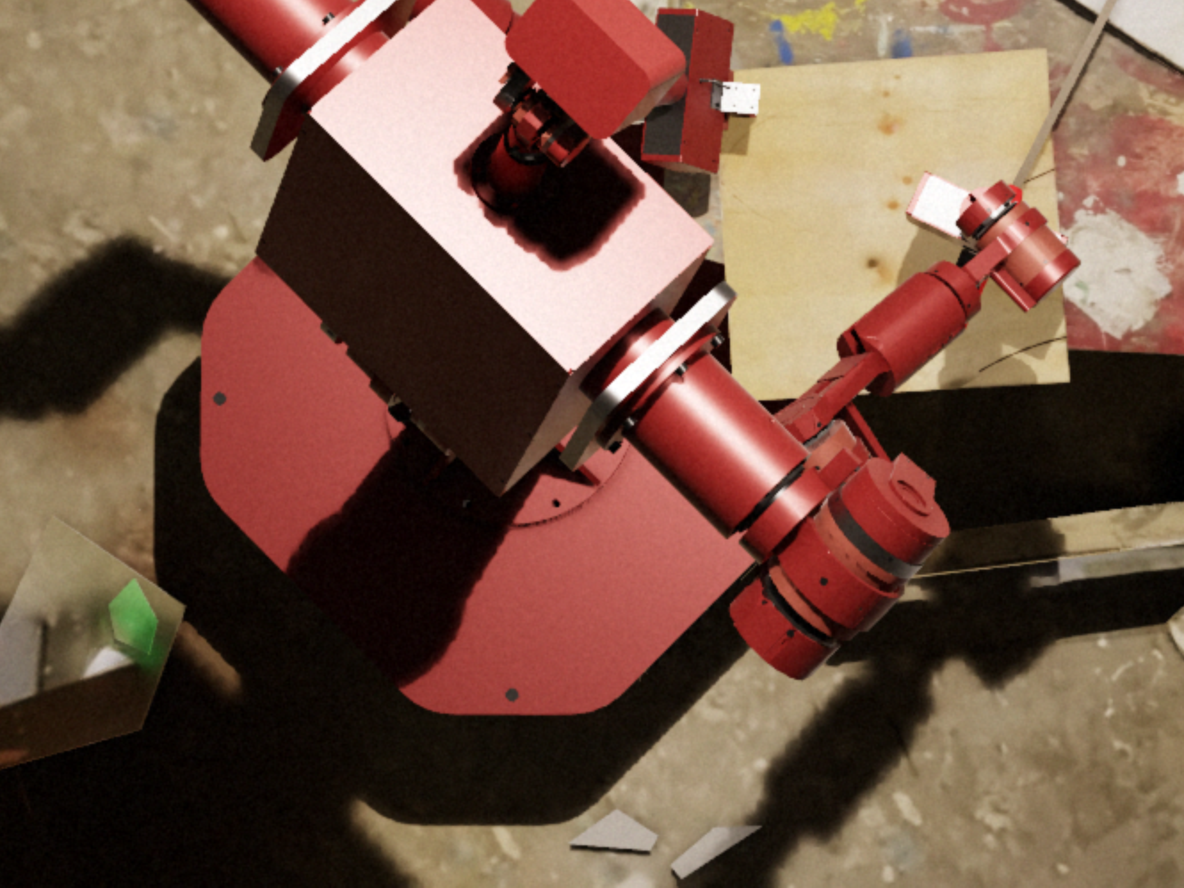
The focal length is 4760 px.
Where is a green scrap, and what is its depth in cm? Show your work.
Pixel: (137, 627)
Opposite edges: (118, 594), (149, 652)
Apparent span = sqrt((149 - 118)^2 + (652 - 594)^2) = 66 px
Physical span ≈ 6.8 cm
Depth = focal length * physical span / apparent span = 4760 * 6.8 / 66 = 490.4 cm
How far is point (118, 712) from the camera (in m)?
4.916
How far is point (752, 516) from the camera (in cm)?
365.0
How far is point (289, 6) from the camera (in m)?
3.707
